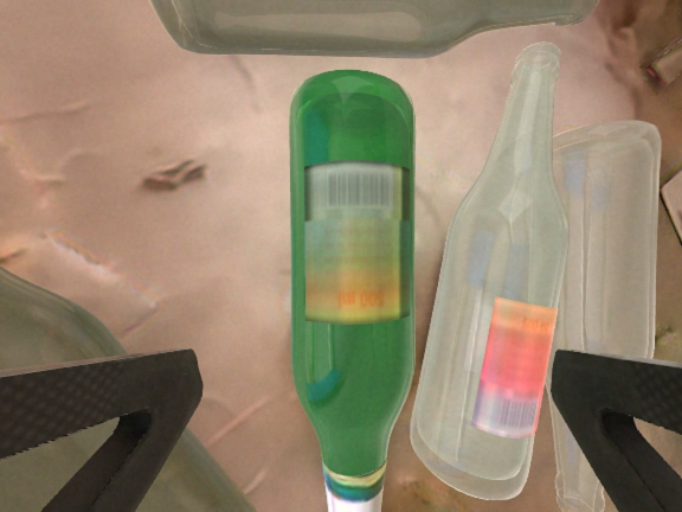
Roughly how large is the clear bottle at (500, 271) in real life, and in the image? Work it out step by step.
Real size ≈ 26.7 cm
Edges: (461, 491), (543, 42)
Size in pixels = √((543 - 461)² + (491 - 42)²) = 456 px
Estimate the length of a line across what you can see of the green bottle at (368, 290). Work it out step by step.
Real size ≈ 6.2 cm
Edges: (291, 290), (414, 290)
Size in pixels = 414 - 291 = 123 px
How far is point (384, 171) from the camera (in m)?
0.123
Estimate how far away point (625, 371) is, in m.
0.047
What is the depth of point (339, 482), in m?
0.140
